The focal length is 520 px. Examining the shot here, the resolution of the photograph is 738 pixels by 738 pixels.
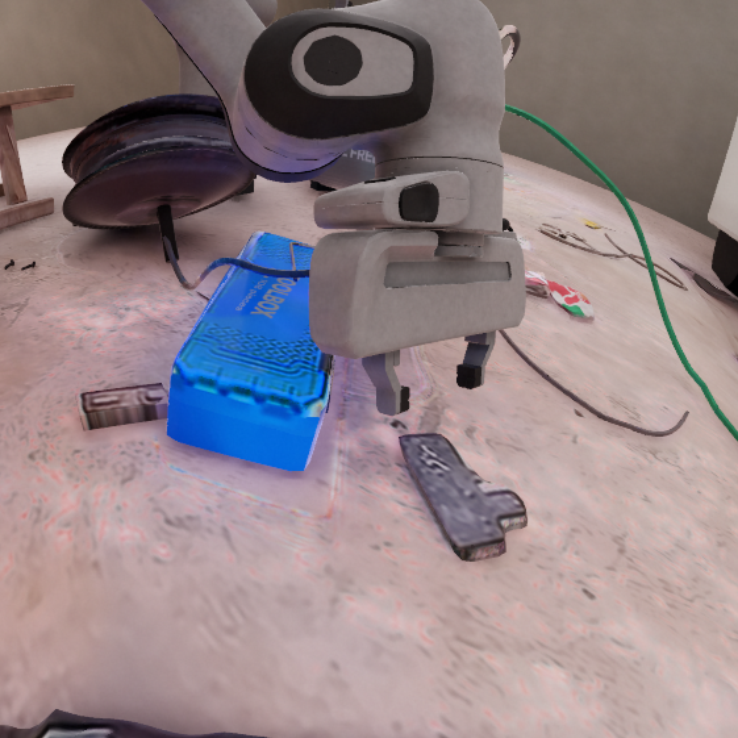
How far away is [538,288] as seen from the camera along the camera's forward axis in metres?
0.821

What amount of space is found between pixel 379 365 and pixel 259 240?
0.949ft

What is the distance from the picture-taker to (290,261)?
520mm

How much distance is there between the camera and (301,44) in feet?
0.819

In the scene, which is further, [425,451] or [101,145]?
[101,145]

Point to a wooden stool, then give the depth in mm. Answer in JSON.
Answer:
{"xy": [12, 186], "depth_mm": 671}

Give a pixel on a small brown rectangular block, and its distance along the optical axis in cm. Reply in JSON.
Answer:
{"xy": [132, 401], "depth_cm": 35.9}

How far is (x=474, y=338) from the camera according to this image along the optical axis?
15.93 inches

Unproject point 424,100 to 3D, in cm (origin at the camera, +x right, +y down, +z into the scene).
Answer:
(2.8, -16.1, 28.0)

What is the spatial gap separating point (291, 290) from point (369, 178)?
53.7 cm

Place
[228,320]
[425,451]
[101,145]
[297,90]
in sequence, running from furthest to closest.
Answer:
1. [101,145]
2. [425,451]
3. [228,320]
4. [297,90]

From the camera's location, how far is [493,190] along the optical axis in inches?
12.39

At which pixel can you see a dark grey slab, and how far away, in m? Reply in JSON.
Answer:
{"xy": [475, 521], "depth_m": 0.363}

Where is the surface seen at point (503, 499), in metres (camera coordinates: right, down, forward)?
(0.107, 0.103, 0.392)

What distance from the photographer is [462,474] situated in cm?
40.4

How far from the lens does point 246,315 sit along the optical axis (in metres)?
0.404

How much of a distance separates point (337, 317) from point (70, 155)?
1.598 ft

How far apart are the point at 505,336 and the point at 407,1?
44.9cm

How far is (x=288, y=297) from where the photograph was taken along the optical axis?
1.474ft

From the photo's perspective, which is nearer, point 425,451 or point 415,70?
point 415,70
